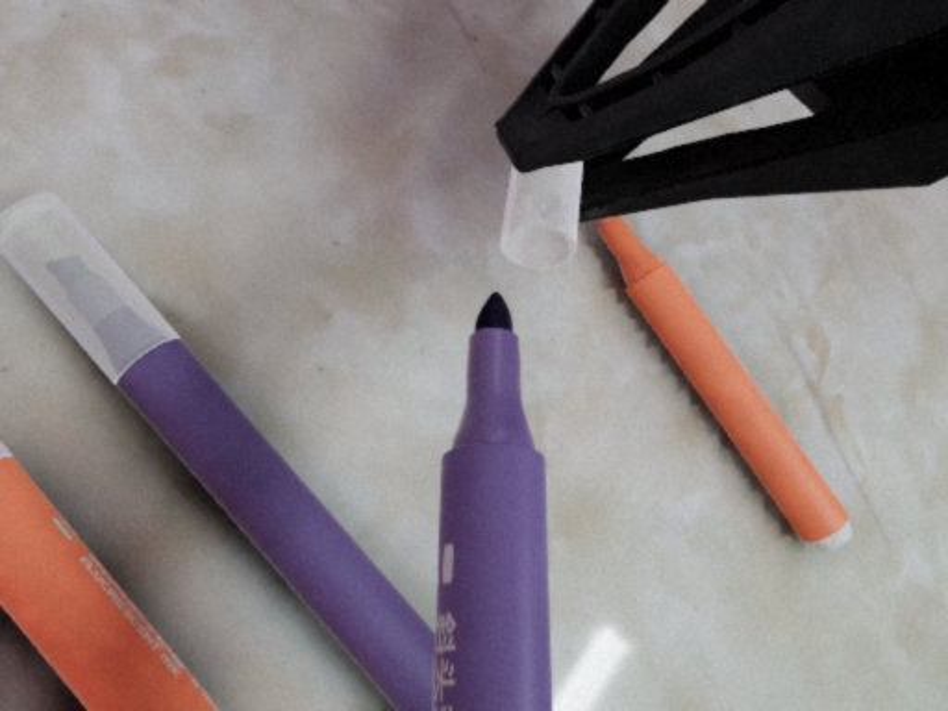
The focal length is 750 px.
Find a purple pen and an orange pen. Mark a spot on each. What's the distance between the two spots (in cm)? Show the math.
Purple pen: pixel (278, 498), depth ≈ 14.3 cm
Orange pen: pixel (784, 461), depth ≈ 21.7 cm
Gap across the image ≈ 12.7 cm
Depth gap = 21.7 - 14.3 = 7.4 cm
Total distance = √(gap across the image² + depth gap²) = √(12.7² + 7.4²) = 14.7 cm
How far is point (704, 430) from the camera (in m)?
0.23
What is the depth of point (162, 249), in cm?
16.5
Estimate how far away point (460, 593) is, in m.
0.09
